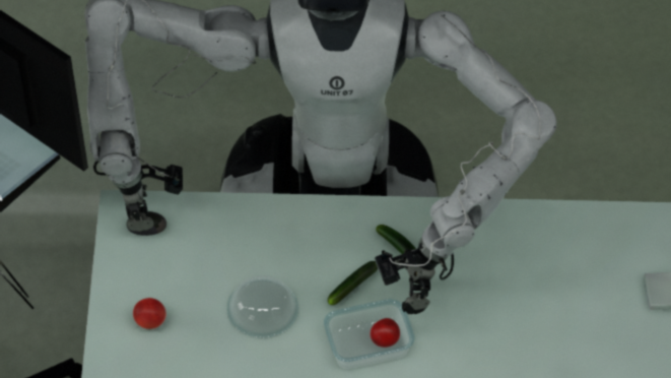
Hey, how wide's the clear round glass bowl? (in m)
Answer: Around 0.16 m.
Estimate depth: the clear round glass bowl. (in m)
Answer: Around 4.47 m.
